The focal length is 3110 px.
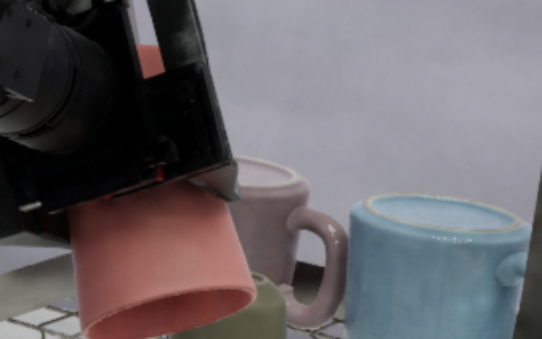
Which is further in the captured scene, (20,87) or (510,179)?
(510,179)

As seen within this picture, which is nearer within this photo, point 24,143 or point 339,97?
point 24,143

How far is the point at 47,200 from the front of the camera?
1456 mm

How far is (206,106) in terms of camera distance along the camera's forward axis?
1.450 m

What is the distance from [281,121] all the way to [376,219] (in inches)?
10.55

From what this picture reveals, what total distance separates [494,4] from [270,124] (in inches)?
6.60

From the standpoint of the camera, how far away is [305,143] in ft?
6.518

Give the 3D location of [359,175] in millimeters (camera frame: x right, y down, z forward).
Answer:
(57, 4, 1980)

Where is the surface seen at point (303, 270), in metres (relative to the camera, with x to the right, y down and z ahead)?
(0.020, 0.061, 1.874)

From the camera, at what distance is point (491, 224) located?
5.769 ft

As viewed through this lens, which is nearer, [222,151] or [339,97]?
[222,151]

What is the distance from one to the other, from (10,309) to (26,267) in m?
0.026

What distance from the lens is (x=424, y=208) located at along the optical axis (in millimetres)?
1781

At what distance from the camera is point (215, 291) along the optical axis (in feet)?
5.055

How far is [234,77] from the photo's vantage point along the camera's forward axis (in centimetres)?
199.2

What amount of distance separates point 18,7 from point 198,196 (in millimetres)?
221

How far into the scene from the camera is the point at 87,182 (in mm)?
1451
